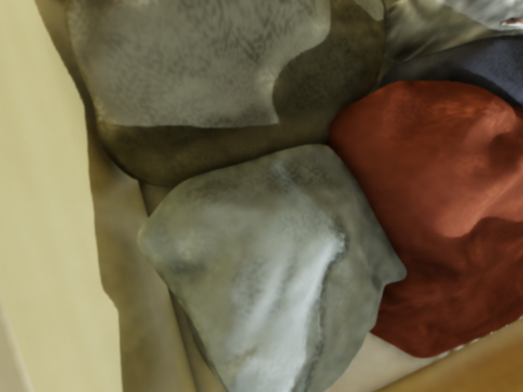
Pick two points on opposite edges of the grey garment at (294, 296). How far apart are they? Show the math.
True span ~ 18.0 cm
Endpoints: (221, 168), (340, 375)
Apparent span = sqrt((340 - 221)**2 + (375 - 168)**2) = 239 px
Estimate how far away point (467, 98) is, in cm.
15.4
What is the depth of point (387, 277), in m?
0.214
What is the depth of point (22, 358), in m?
0.073
